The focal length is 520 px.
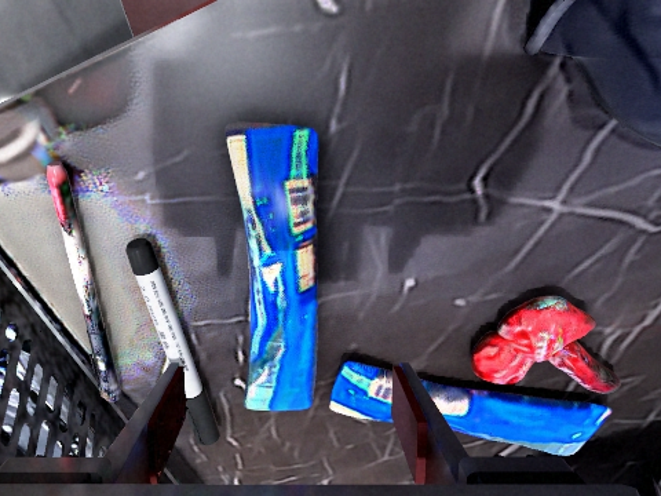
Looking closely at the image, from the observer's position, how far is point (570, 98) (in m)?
0.237

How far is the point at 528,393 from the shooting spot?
33.5 cm

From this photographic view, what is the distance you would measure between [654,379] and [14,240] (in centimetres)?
38.1

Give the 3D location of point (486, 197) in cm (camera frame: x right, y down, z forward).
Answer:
(7.7, -2.5, 26.0)

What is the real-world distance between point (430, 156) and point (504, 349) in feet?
0.390

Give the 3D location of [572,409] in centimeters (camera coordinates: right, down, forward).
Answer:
(14.7, 9.9, 32.5)

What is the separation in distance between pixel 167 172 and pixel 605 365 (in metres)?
0.281

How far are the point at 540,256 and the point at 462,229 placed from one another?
0.048 meters

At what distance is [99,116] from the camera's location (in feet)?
0.732

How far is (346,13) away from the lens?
0.691 ft

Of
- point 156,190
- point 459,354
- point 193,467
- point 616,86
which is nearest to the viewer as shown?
point 616,86

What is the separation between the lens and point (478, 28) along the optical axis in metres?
0.218

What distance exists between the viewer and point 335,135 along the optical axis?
0.777ft

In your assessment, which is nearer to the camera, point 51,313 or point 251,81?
point 251,81

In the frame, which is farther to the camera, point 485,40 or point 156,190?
point 156,190

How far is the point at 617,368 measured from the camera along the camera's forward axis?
1.077ft

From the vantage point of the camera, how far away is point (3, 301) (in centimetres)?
25.1
